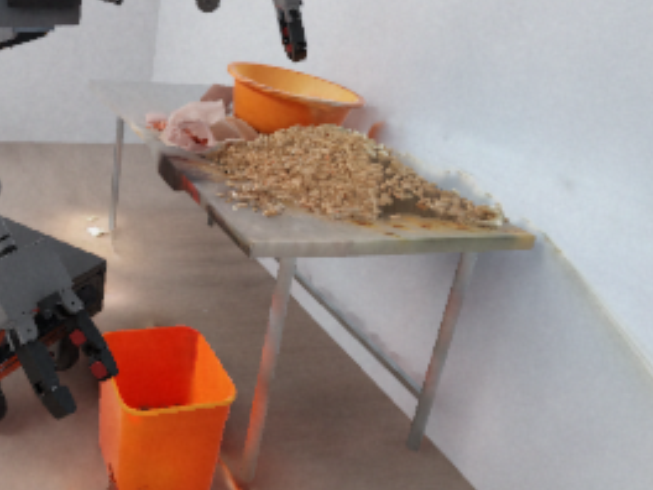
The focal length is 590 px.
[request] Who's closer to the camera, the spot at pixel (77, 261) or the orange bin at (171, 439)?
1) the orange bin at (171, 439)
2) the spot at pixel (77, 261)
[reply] 1) the orange bin at (171, 439)
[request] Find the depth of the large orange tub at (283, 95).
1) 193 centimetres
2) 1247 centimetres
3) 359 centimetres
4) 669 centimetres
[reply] 1) 193 centimetres
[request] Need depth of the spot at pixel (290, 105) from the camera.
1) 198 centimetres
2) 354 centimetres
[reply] 1) 198 centimetres
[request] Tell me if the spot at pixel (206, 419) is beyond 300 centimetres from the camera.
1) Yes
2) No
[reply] 2) No
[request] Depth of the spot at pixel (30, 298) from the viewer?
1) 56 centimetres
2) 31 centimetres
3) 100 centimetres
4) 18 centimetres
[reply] 3) 100 centimetres
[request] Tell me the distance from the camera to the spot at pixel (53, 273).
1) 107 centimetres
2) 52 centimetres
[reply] 1) 107 centimetres
